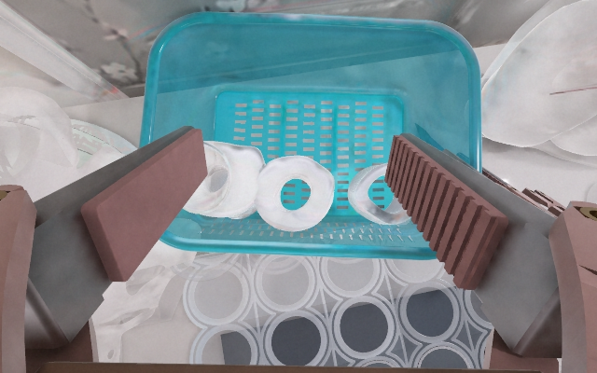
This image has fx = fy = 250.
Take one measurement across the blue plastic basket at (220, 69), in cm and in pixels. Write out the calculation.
True size ≈ 29.8 cm
Edges: (140, 128), (482, 142)
Apparent size = √((482 − 140)² + (142 − 128)²) = 342 px
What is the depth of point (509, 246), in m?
0.047
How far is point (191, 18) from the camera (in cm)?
22.6
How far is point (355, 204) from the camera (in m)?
0.272
